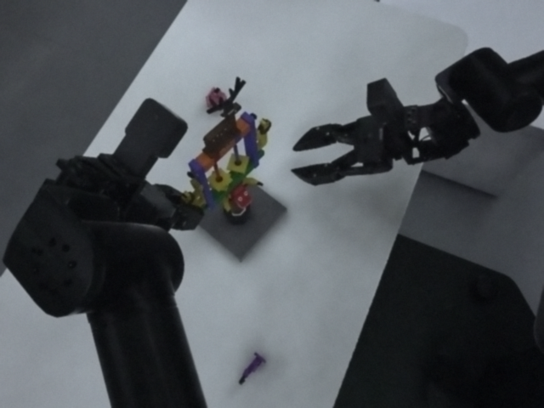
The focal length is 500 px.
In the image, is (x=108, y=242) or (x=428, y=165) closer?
(x=108, y=242)

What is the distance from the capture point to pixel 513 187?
1.766 metres

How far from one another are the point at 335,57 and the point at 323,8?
0.134 m

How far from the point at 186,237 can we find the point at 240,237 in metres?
0.099

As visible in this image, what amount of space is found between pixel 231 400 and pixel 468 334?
741 mm

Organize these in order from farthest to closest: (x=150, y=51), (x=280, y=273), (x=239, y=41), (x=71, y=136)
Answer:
(x=150, y=51) > (x=71, y=136) > (x=239, y=41) > (x=280, y=273)

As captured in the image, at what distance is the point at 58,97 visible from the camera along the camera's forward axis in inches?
78.36

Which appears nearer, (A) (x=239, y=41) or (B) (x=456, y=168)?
(A) (x=239, y=41)

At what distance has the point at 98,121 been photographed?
6.358ft

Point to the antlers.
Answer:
(224,104)

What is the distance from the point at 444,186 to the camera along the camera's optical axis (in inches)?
69.91

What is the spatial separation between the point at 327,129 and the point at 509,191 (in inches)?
45.88

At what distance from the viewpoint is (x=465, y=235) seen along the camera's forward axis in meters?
1.700

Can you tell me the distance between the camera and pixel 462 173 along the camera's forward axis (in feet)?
5.621

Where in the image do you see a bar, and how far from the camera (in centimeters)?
[203,157], 66.3 centimeters

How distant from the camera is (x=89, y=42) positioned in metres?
2.099

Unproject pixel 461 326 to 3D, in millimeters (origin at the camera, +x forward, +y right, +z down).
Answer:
(1276, 479, 311)

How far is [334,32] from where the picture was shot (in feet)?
3.509

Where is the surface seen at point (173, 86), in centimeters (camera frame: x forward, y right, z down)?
(102.3, -19.9, -23.9)
